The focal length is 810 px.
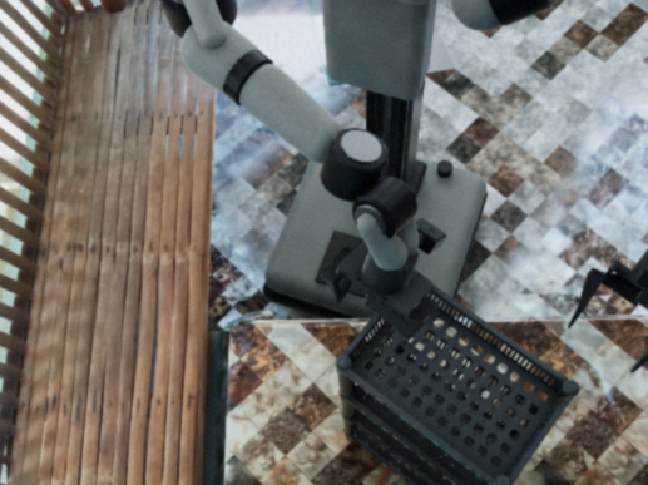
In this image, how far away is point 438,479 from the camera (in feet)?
4.242

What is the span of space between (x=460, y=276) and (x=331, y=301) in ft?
1.168

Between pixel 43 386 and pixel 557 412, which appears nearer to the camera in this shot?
pixel 557 412

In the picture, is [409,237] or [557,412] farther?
[557,412]

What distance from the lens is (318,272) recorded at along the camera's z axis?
2045 mm

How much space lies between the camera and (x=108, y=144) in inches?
70.12

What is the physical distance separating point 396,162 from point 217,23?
3.256ft

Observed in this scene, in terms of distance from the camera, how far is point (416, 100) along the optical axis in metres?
1.690

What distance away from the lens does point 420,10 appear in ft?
3.922

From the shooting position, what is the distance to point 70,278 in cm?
165.7

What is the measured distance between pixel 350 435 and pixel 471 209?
0.858 meters

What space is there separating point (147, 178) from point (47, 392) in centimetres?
49.3

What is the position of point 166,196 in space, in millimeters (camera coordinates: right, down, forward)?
(-336, -99, 1723)

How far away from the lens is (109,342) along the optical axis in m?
1.598

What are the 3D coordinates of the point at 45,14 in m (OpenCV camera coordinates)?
(-0.650, -0.533, 1.892)

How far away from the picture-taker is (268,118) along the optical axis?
0.906m

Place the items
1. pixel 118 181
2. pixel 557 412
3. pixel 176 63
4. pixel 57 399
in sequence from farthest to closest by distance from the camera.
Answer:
pixel 176 63
pixel 118 181
pixel 57 399
pixel 557 412
